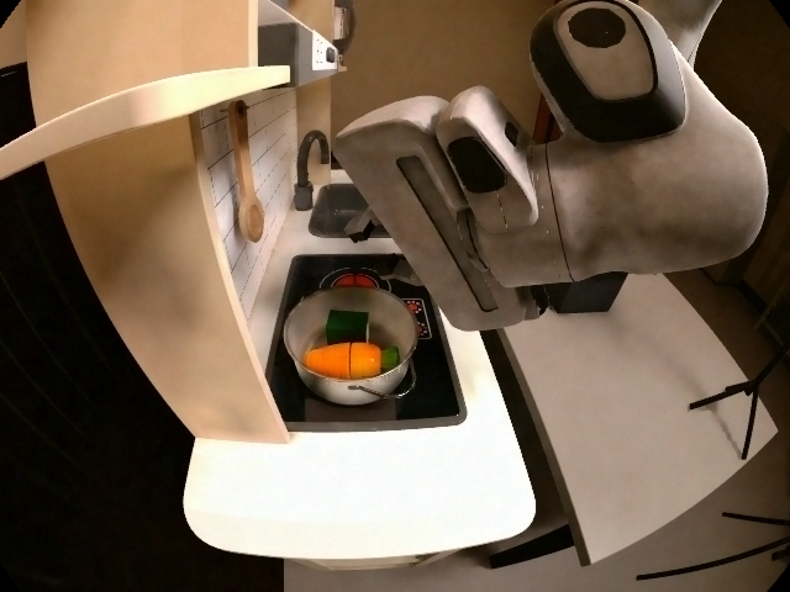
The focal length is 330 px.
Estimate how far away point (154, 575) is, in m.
0.420
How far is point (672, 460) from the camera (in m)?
0.332
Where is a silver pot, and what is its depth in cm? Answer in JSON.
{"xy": [401, 320], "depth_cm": 32.5}
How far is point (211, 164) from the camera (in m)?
0.245
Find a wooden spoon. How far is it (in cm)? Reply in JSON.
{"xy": [240, 127], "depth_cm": 25.0}
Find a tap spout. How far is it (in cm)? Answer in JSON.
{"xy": [304, 157], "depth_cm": 53.2}
